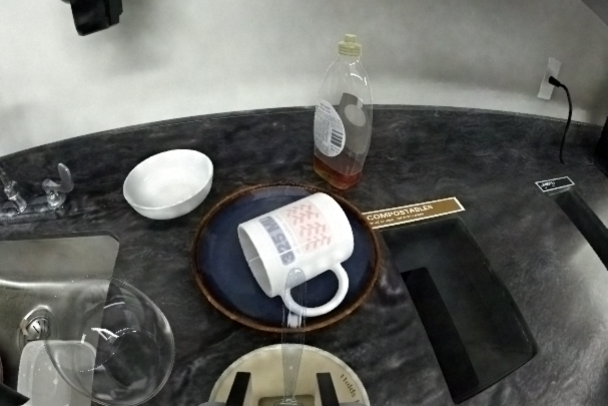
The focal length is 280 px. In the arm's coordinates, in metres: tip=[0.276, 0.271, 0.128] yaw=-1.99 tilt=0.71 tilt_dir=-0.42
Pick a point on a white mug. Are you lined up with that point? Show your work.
White mug: at (310, 233)
Going straight down, the gripper lands at: (284, 402)
Offset right in the image ≈ 0.022 m
Offset up in the image ≈ 0.145 m
Image right, in the arm's axes = (cos(yaw), sin(yaw)) = (cos(-1.99), sin(-1.99)) = (-0.407, -0.913)
Image up, in the arm's axes = (-sin(yaw), cos(yaw)) = (0.913, -0.407)
Move = offset right × image right + offset up × image up = 0.022 × (-0.407, -0.913) + 0.145 × (0.913, -0.407) = (0.123, -0.079) m
New position = tip + move = (0.276, 0.271) + (0.123, -0.079) = (0.399, 0.192) m
Length of the move = √(0.123² + (-0.079)²) = 0.146 m
Lined up (within 0.02 m)? 0.146 ≥ 0.02, so no
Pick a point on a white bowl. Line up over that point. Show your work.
White bowl: at (150, 188)
Going straight down, the gripper lands at: (284, 402)
Offset right in the image ≈ -0.218 m
Offset up in the image ≈ 0.292 m
Image right, in the arm's axes = (cos(yaw), sin(yaw)) = (cos(-1.99), sin(-1.99)) = (-0.407, -0.913)
Image up, in the arm's axes = (-sin(yaw), cos(yaw)) = (0.913, -0.407)
Move = offset right × image right + offset up × image up = -0.218 × (-0.407, -0.913) + 0.292 × (0.913, -0.407) = (0.355, 0.080) m
New position = tip + move = (0.276, 0.271) + (0.355, 0.080) = (0.631, 0.351) m
Length of the move = √(0.355² + 0.080²) = 0.364 m
Lined up before the move (within 0.02 m)? 0.364 ≥ 0.02, so no
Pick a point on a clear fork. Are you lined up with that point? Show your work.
Clear fork: at (298, 285)
Going straight down, the gripper lands at: (284, 402)
Offset right in the image ≈ 0.008 m
Offset up in the image ≈ 0.052 m
Image right, in the arm's axes = (cos(yaw), sin(yaw)) = (cos(-1.99), sin(-1.99)) = (-0.407, -0.913)
Image up, in the arm's axes = (-sin(yaw), cos(yaw)) = (0.913, -0.407)
Move = offset right × image right + offset up × image up = 0.008 × (-0.407, -0.913) + 0.052 × (0.913, -0.407) = (0.044, -0.028) m
New position = tip + move = (0.276, 0.271) + (0.044, -0.028) = (0.320, 0.243) m
Length of the move = √(0.044² + (-0.028)²) = 0.052 m
Lined up (within 0.02 m)? 0.052 ≥ 0.02, so no
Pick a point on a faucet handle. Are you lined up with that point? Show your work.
Faucet handle: at (66, 176)
Going straight down, the gripper lands at: (284, 402)
Offset right in the image ≈ -0.317 m
Offset up in the image ≈ 0.229 m
Image right, in the arm's axes = (cos(yaw), sin(yaw)) = (cos(-1.99), sin(-1.99)) = (-0.407, -0.913)
Image up, in the arm's axes = (-sin(yaw), cos(yaw)) = (0.913, -0.407)
Move = offset right × image right + offset up × image up = -0.317 × (-0.407, -0.913) + 0.229 × (0.913, -0.407) = (0.338, 0.196) m
New position = tip + move = (0.276, 0.271) + (0.338, 0.196) = (0.614, 0.467) m
Length of the move = √(0.338² + 0.196²) = 0.391 m
Lined up (within 0.02 m)? 0.391 ≥ 0.02, so no
